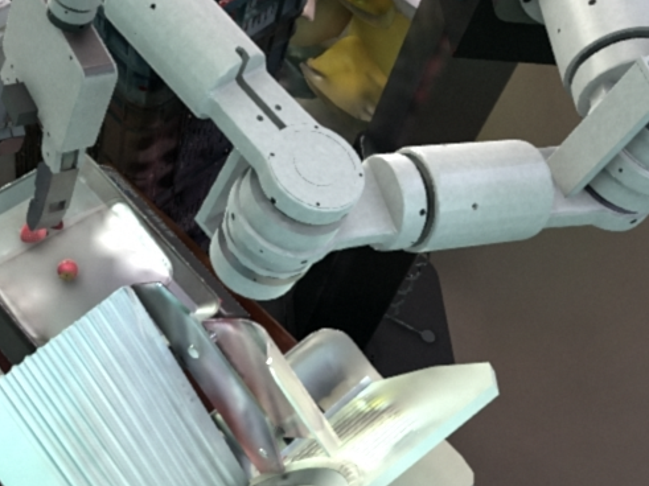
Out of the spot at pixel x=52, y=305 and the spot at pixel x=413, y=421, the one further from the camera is the spot at pixel x=52, y=305.
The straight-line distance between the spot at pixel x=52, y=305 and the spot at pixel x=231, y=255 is 22 inches.
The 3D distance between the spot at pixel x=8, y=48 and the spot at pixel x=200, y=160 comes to 31 inches.
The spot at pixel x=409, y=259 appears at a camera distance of 70 inches.
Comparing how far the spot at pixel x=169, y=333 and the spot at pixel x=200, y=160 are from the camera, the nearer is the spot at pixel x=169, y=333.
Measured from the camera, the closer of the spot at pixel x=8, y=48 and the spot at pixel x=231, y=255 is the spot at pixel x=231, y=255.
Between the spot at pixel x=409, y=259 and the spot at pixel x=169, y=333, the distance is 28 inches.
